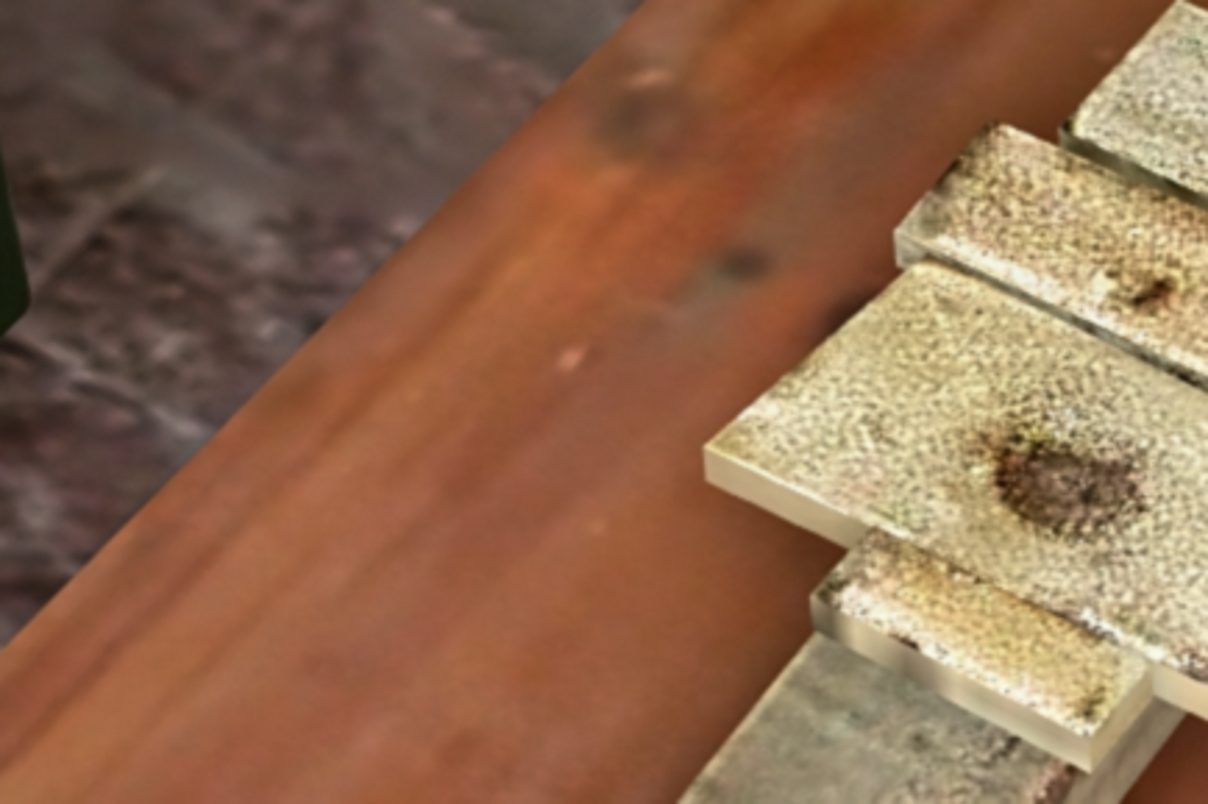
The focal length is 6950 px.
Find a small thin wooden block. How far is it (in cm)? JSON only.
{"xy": [894, 577], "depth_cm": 102.7}
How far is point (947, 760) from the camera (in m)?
1.016
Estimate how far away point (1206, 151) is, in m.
1.081
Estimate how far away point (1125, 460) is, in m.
1.040
